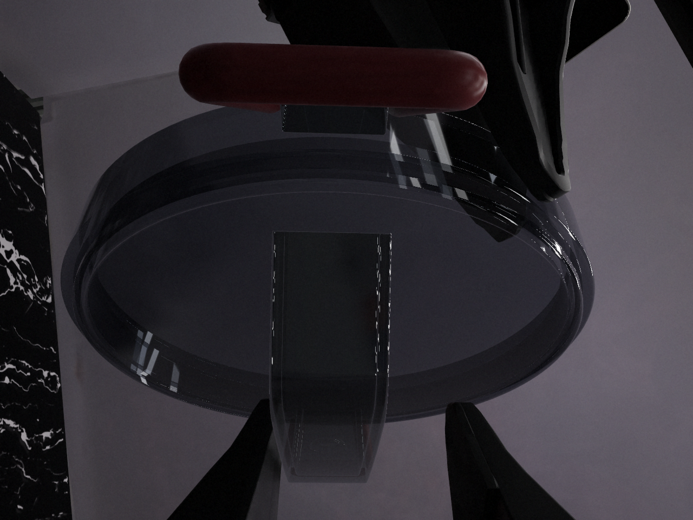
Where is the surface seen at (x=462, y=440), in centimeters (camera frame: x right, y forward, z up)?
(3.1, 13.3, -4.8)

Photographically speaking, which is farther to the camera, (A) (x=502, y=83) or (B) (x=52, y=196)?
(B) (x=52, y=196)

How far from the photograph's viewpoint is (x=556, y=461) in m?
0.579

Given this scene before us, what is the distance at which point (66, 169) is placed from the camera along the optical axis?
68.6 centimetres

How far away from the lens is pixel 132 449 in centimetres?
58.1

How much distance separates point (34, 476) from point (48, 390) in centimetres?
9.3

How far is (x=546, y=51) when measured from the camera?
0.128 metres

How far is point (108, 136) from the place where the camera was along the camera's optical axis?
709mm

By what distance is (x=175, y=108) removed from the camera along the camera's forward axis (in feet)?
2.397

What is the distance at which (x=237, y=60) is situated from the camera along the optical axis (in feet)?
0.189

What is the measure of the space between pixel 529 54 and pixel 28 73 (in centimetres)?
77.2

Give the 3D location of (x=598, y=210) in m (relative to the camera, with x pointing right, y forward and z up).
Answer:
(0.344, 0.685, 0.068)

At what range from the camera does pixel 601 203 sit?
2.258 ft

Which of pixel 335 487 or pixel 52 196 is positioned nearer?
pixel 335 487

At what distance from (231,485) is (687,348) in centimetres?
68.3

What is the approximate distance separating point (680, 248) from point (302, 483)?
571 mm

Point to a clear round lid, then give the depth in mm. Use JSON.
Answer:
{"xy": [236, 225], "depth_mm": 100}

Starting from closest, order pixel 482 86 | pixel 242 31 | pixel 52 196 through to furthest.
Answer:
1. pixel 482 86
2. pixel 52 196
3. pixel 242 31
